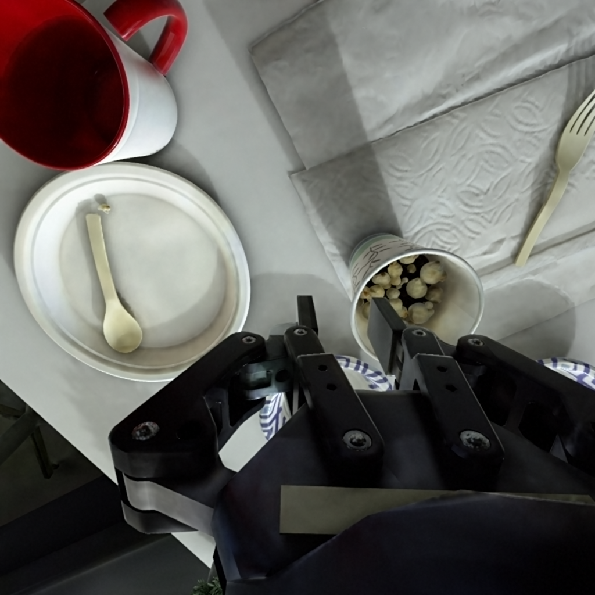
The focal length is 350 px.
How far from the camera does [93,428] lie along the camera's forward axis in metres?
0.424

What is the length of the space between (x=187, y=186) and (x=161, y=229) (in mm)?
55

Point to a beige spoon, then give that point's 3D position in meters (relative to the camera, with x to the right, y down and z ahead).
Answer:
(129,335), at (-0.178, 0.040, 0.368)

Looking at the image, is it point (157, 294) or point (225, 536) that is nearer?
point (225, 536)

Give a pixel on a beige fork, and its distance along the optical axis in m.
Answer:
(564, 155), 0.297 m

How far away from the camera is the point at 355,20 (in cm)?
26.3

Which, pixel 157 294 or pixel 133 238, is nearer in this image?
pixel 133 238

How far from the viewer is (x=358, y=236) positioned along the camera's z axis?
329 millimetres

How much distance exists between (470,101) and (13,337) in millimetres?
504

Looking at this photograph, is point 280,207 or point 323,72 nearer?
point 323,72

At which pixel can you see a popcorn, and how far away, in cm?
(429, 271), 26.2 cm

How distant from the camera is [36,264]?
33.1cm

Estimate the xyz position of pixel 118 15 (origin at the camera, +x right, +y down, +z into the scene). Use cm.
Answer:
(-9.7, -15.3, 18.9)

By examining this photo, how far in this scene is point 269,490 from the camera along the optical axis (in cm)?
6.9

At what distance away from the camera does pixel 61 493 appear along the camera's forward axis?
151.1 cm

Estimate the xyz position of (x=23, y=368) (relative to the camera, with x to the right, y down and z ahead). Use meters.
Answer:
(-0.308, 0.079, 0.390)

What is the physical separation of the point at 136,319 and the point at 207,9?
0.282m

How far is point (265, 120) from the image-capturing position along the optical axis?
0.967 feet

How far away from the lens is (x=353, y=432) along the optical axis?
75 millimetres

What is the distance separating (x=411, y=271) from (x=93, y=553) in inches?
46.46
